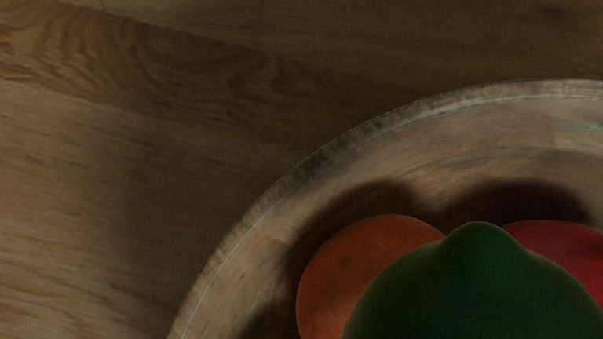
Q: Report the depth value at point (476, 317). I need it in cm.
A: Somewhere near 11.3 cm.
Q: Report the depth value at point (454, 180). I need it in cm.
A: Somewhere near 27.3 cm.
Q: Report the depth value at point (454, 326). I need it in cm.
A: Somewhere near 11.3 cm.
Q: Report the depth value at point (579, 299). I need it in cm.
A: Somewhere near 11.9 cm.
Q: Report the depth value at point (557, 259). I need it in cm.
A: Somewhere near 24.4 cm.
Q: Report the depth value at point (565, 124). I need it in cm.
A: Somewhere near 23.4 cm.
